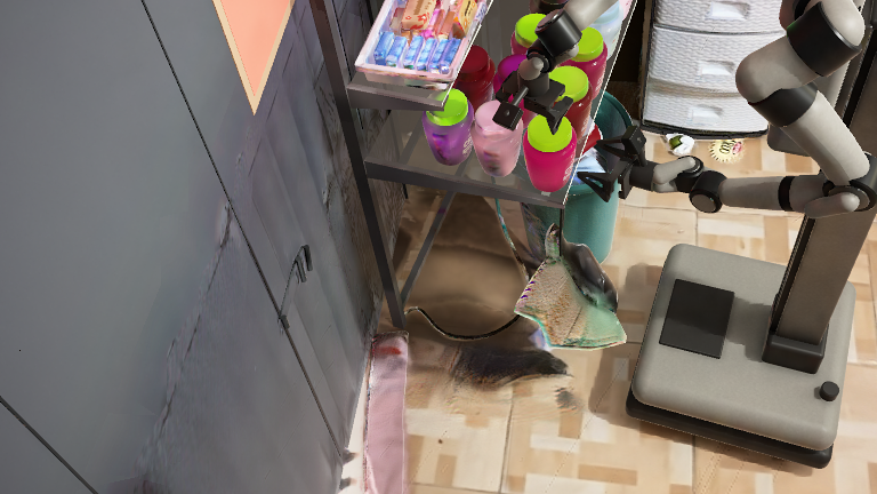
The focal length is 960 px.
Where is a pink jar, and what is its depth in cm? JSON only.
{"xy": [552, 165], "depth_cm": 190.4}
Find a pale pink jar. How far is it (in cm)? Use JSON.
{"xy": [490, 154], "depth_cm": 194.6}
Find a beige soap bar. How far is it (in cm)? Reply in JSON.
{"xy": [413, 14], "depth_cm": 190.2}
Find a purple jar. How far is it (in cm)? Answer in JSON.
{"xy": [445, 149], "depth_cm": 200.2}
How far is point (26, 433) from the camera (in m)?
1.036
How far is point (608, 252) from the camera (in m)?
2.725
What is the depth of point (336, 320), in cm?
225.2
